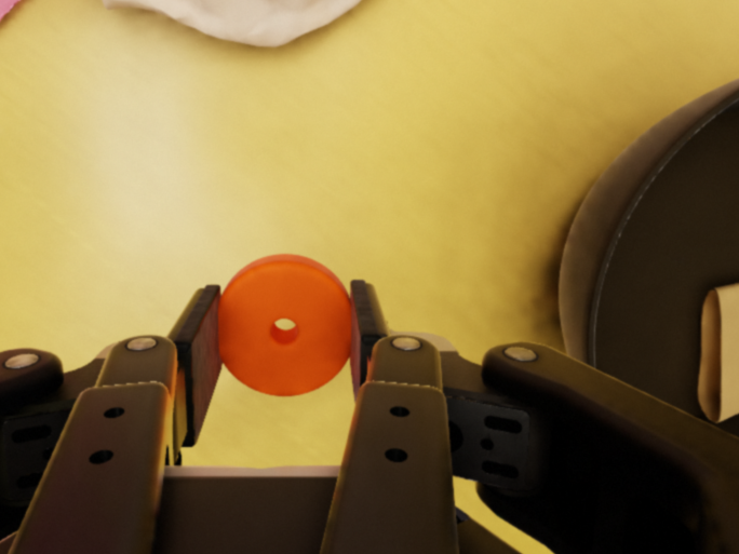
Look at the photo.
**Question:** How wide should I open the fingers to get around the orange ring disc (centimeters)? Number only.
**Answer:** 3.3

